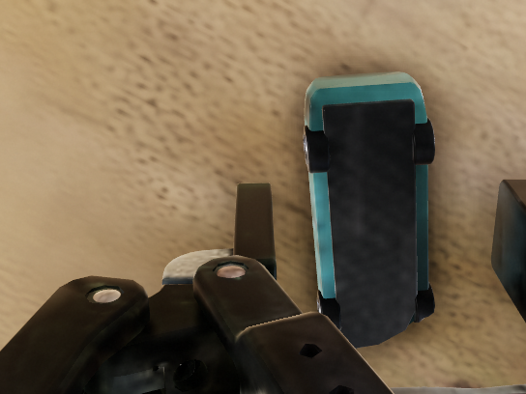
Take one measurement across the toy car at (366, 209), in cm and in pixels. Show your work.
Real size ≈ 2.7 cm
Opposite edges: (312, 214), (428, 205)
Size in the image = √((428 − 312)² + (214 − 205)²) = 116 px
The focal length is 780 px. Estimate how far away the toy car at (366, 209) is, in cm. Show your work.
Distance = focal length × real size / size in the image = 780 × 2.7 / 116 = 18.2 cm
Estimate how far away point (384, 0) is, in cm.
18.1
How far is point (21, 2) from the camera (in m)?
0.17
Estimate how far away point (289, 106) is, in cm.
18.5
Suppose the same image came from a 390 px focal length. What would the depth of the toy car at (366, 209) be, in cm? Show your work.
Distance = focal length × real size / size in the image = 390 × 2.7 / 116 = 9.1 cm
